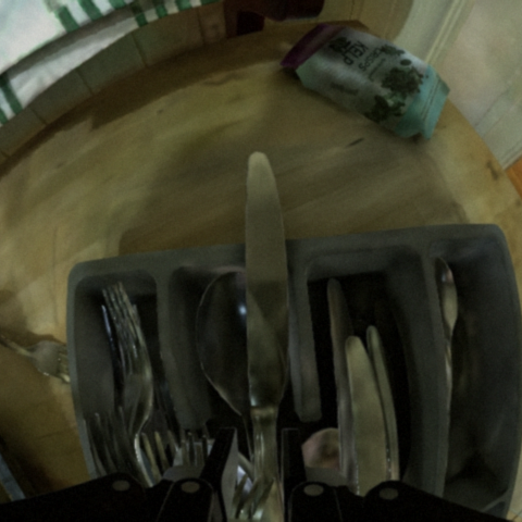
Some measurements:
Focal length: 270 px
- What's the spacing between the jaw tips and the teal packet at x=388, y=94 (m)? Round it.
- About 0.23 m
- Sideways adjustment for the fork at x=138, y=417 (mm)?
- Left: 64 mm
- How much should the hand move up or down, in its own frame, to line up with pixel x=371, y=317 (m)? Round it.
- Up: 0.05 m
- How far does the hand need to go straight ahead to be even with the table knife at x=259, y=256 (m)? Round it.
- About 0.01 m
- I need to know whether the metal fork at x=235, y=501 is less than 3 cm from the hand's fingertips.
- No
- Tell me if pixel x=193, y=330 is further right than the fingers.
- No
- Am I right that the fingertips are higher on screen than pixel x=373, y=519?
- Yes
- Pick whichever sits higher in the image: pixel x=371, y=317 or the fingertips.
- Pixel x=371, y=317
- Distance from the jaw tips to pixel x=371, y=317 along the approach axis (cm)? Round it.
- About 5 cm
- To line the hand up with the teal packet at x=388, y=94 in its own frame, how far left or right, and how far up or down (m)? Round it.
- Right: 0.09 m and up: 0.20 m
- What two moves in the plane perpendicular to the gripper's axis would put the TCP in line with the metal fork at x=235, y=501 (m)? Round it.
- Left: 0.01 m and down: 0.04 m
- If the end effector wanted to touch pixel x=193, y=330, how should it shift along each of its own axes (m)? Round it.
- Left: 0.04 m, up: 0.05 m and forward: 0.04 m
